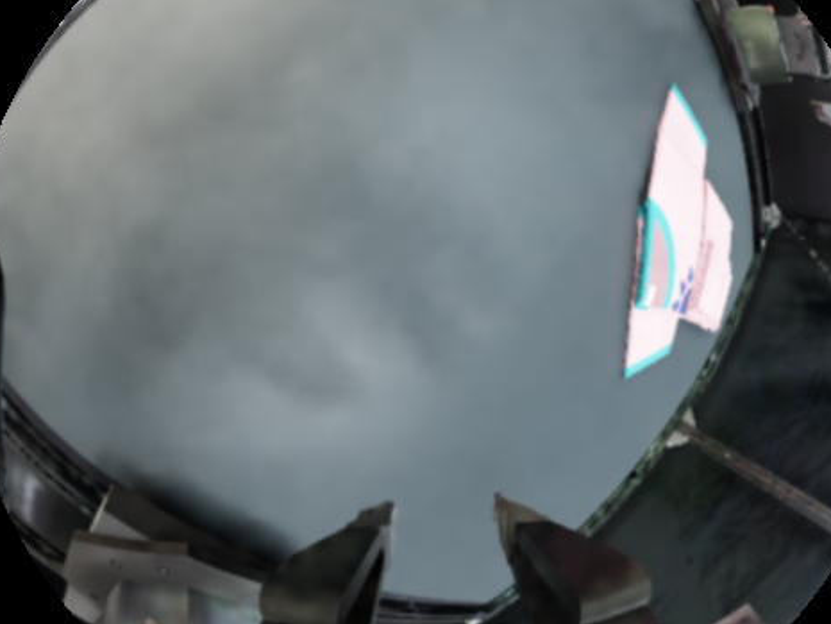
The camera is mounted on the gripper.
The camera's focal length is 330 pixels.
[request] wrist view, fingers at the surface at (688,174), up or down?
[reply] Up
[request] Please estimate how far the surface at (688,174) lies ahead of the gripper tips along its pointing axis.
[reply] 14.9 centimeters
[request] Tool frame: the surface at (445,219)'s up/down offset from the tool axis?
[reply] Up 12.5 centimeters
[request] In this picture, how far from the camera is the surface at (445,219)?
[reply] 16.3 centimeters
[request] gripper has to go left to reach the surface at (688,174)?
[reply] No
